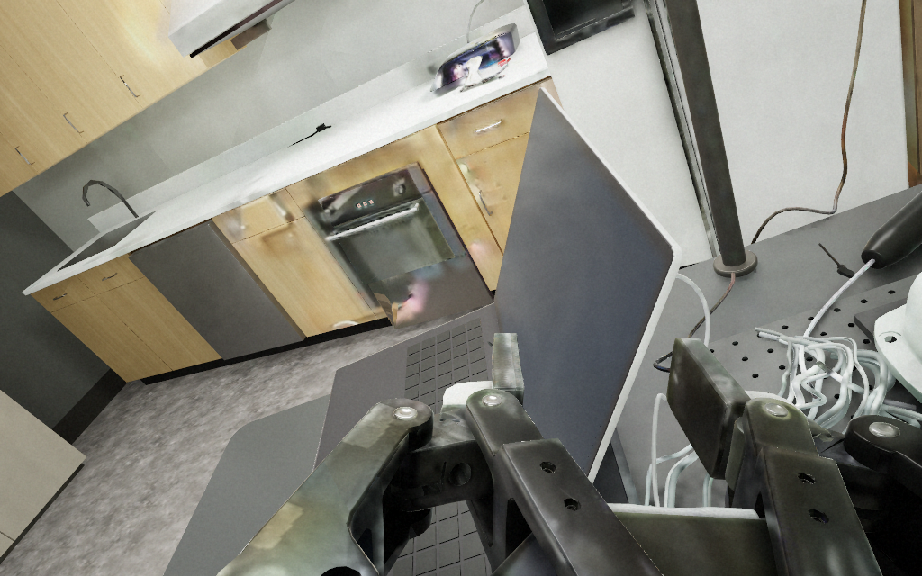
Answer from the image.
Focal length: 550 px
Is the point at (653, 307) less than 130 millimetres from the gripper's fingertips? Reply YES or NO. YES
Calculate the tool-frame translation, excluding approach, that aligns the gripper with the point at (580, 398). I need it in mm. 24 millimetres to the right, 89 millimetres down
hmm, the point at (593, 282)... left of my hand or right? Right
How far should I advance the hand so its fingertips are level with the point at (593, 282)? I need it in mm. 154 millimetres
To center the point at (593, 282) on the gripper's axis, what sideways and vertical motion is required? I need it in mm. 31 millimetres to the right, 25 millimetres down
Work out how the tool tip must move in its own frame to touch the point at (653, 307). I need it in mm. 42 millimetres to the right, 11 millimetres down, 78 millimetres forward
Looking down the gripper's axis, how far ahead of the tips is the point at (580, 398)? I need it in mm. 132 millimetres
